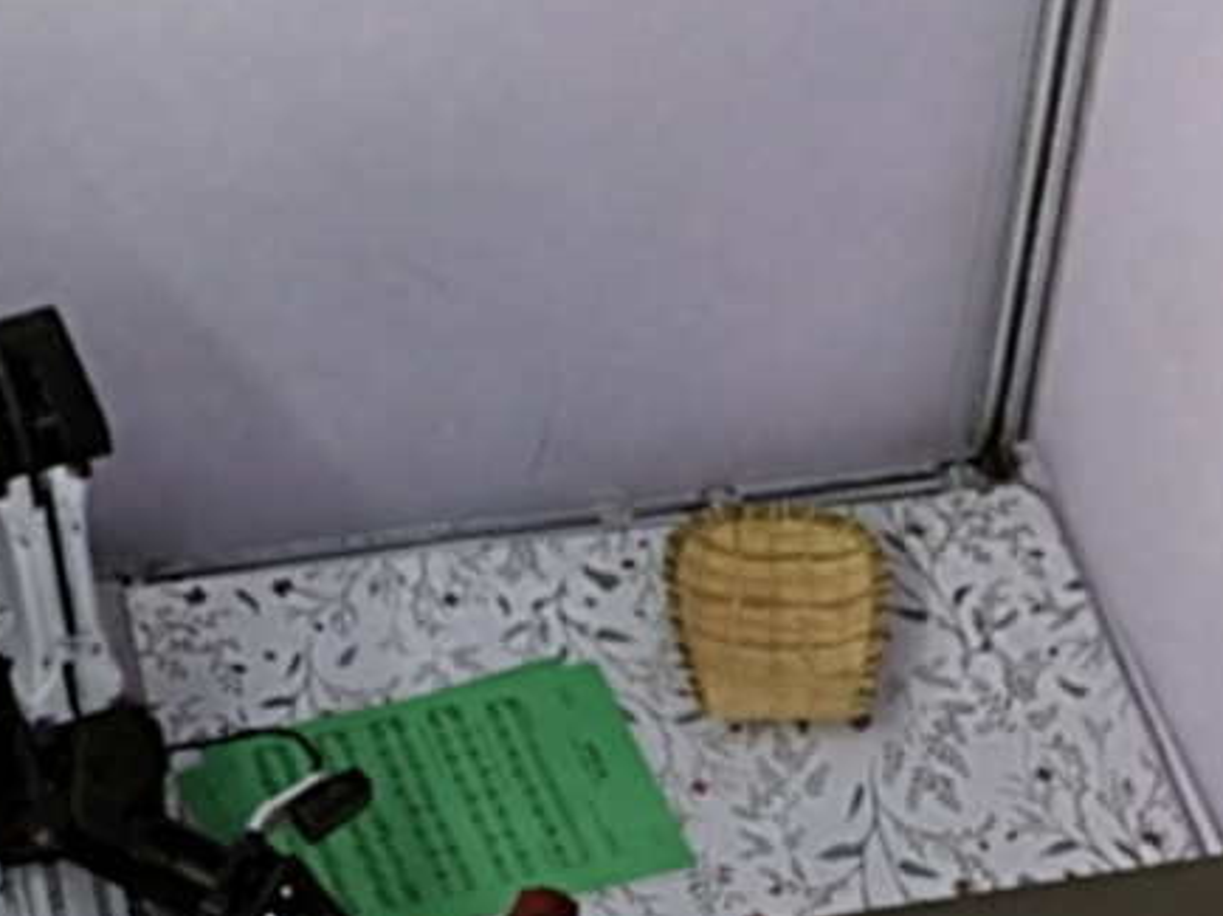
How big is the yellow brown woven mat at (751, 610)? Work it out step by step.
Real size ≈ 16.2 cm
Edge pixels: (665, 610), (886, 610)
Size in pixels = 886 − 665 = 221 px
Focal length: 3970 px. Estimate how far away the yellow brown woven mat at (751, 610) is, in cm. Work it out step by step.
Distance from the camera = focal length × real size / size in pixels = 3970 × 16.2 / 221 = 291.0 cm
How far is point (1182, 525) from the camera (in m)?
2.826
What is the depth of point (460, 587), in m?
2.922
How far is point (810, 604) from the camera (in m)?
2.931
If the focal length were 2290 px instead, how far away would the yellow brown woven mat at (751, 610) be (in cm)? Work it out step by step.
Distance from the camera = focal length × real size / size in pixels = 2290 × 16.2 / 221 = 167.9 cm
